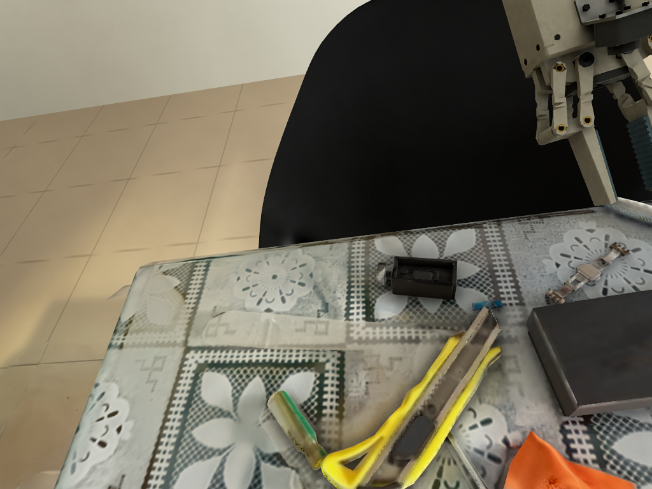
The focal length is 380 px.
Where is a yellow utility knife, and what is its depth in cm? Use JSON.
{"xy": [400, 433], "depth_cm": 24.6}
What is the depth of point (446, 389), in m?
0.26
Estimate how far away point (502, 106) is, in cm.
69.8
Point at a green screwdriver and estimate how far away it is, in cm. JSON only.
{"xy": [288, 412], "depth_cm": 26.5}
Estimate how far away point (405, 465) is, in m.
0.24
